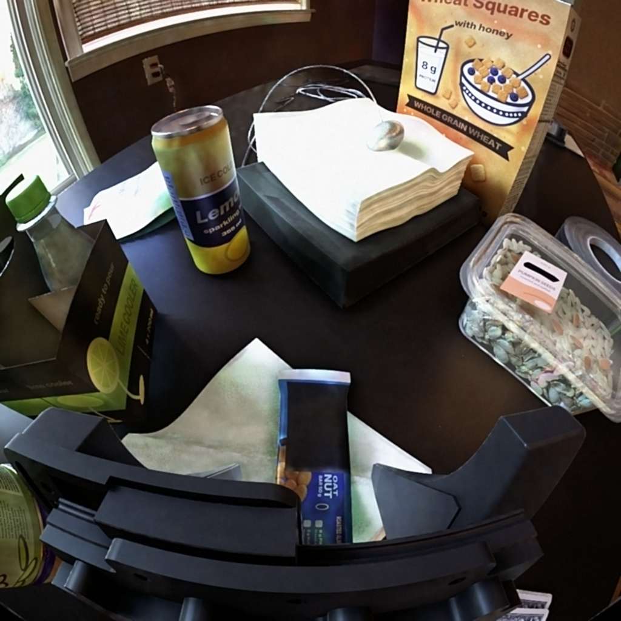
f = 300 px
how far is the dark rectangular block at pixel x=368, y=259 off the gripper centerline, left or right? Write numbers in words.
right by fifty millimetres

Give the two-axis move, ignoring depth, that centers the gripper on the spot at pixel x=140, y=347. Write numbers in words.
left by one hundred twenty-nine millimetres, up by thirty millimetres

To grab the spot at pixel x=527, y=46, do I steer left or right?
right

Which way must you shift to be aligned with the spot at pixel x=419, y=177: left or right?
right

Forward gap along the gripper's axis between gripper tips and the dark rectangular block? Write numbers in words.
one hundred thirty-three millimetres

